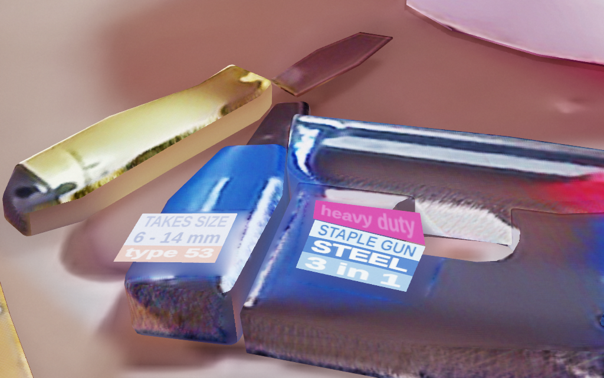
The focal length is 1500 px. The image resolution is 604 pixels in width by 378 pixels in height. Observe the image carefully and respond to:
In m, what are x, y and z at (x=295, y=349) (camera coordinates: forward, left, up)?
(0.587, 0.003, -0.063)

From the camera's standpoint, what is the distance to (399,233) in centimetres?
60.7

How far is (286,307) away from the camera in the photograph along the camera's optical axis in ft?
1.914

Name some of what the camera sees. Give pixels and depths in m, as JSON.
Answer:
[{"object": "yellow utility knife", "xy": [69, 172], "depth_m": 0.677}]

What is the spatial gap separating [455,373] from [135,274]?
132mm

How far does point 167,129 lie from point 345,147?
0.315ft

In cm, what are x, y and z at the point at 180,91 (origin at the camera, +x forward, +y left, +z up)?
(71.9, 5.8, 4.7)

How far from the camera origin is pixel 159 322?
60.2cm

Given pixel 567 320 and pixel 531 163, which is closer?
pixel 567 320

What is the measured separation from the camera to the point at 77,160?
0.683 meters

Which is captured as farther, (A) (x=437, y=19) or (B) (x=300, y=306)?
(A) (x=437, y=19)

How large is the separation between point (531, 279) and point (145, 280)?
0.497 feet

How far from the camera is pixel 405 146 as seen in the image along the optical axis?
64.2cm

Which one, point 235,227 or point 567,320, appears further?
point 235,227

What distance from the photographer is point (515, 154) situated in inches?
24.84

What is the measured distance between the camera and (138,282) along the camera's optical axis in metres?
0.592

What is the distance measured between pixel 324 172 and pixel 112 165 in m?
0.104

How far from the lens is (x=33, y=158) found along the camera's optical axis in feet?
2.255
